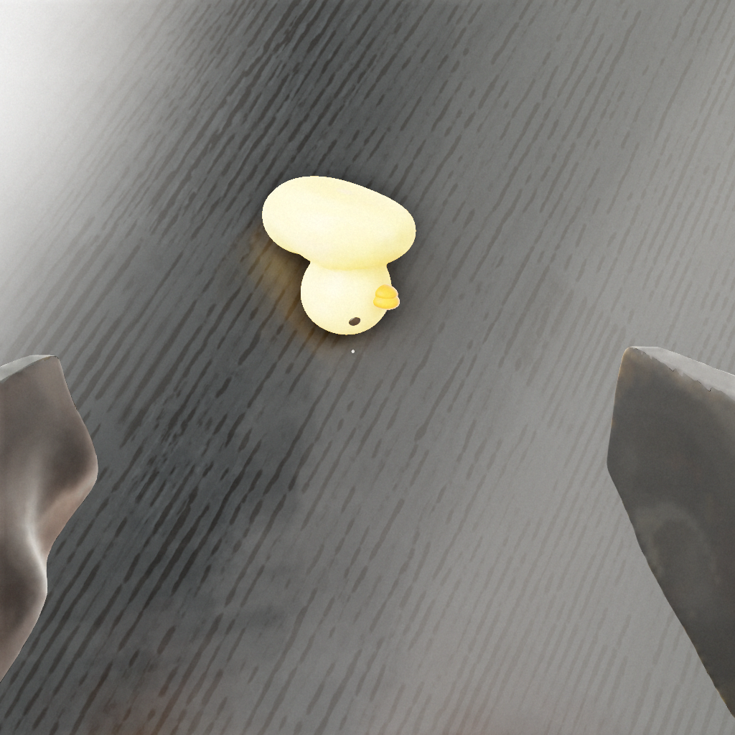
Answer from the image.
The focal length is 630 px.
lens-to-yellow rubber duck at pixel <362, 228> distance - 7 inches
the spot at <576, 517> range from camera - 9 inches
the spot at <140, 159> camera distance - 8 inches
